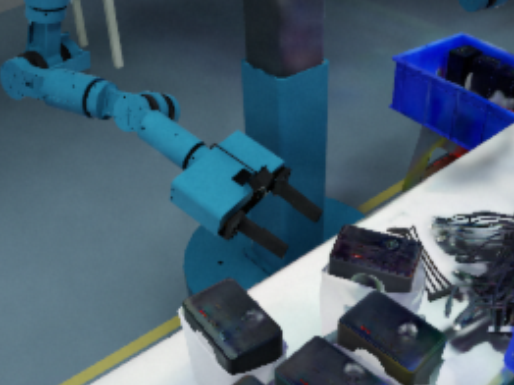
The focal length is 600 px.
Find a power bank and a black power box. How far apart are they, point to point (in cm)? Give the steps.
Power bank: at (375, 330), depth ≈ 61.5 cm
Black power box: at (363, 262), depth ≈ 69.2 cm
Difference in the image plane ≈ 7.0 cm
Depth difference = 69.2 − 61.5 = 7.7 cm
Total distance = √(difference in the image plane² + depth difference²) = √(7.0² + 7.7²) = 10.4 cm
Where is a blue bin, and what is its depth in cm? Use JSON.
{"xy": [416, 79], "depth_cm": 167.2}
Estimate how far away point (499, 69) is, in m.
1.674
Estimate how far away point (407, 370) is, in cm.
57.5
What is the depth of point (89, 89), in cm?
89.3
